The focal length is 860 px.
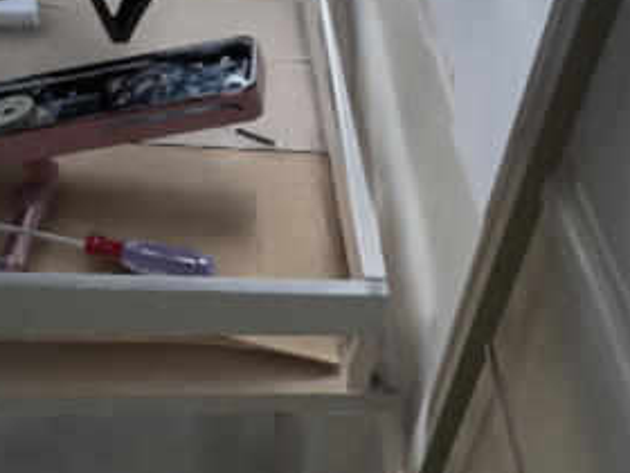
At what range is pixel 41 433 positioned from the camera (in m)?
1.087

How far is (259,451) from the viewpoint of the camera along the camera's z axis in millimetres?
1104

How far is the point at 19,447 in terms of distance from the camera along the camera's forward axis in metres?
1.069

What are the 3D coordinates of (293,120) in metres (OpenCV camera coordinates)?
(-0.021, -0.112, 0.828)

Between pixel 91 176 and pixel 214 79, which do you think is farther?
pixel 91 176

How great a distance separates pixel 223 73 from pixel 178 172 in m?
0.122

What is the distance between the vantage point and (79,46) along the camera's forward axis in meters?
0.881

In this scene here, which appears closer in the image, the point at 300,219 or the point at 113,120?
the point at 113,120

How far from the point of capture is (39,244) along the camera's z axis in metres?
0.660

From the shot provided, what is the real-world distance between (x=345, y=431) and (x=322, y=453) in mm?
30

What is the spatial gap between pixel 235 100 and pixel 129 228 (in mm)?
148

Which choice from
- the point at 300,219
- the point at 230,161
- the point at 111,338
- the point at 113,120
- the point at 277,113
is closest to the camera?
the point at 111,338

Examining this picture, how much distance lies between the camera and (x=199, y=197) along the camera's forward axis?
2.383ft

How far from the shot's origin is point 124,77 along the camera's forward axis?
66.9 centimetres

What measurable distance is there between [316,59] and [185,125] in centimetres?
20.1

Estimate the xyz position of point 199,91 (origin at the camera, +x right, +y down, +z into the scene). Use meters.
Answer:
(-0.086, -0.108, 0.643)

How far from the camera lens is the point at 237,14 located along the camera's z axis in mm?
976
